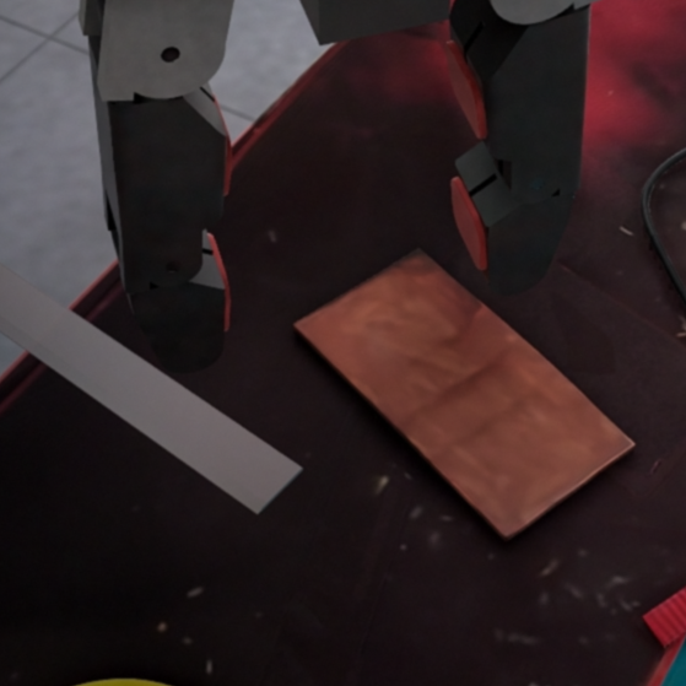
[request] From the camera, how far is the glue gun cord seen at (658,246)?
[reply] 670 millimeters
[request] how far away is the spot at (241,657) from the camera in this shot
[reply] 552 millimeters
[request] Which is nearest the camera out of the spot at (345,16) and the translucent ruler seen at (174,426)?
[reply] The spot at (345,16)
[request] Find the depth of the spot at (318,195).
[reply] 702 millimeters
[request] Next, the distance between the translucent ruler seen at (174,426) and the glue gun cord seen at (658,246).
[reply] 236 millimeters
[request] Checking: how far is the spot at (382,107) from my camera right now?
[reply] 742 millimeters
